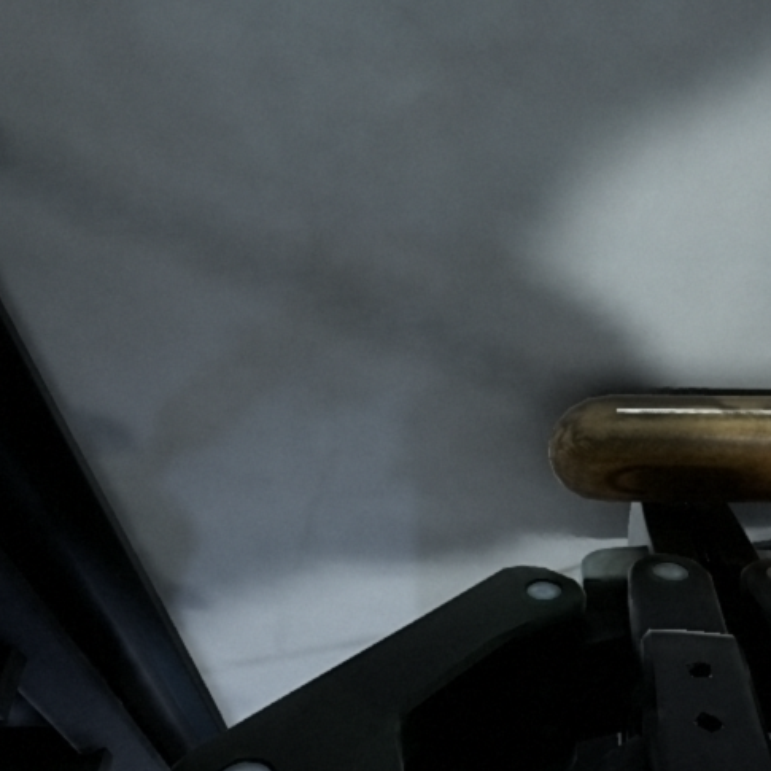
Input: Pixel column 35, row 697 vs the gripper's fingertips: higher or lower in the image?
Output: Lower.
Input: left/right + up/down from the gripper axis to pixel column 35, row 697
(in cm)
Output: Left 13.2 cm; down 4.5 cm.
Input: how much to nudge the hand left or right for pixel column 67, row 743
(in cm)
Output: Left 14.0 cm.
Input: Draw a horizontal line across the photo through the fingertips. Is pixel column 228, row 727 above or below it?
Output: Below.
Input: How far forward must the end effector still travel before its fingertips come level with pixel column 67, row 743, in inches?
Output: 1.2 in.
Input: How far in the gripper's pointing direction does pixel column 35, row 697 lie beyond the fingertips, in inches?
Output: 0.3 in.
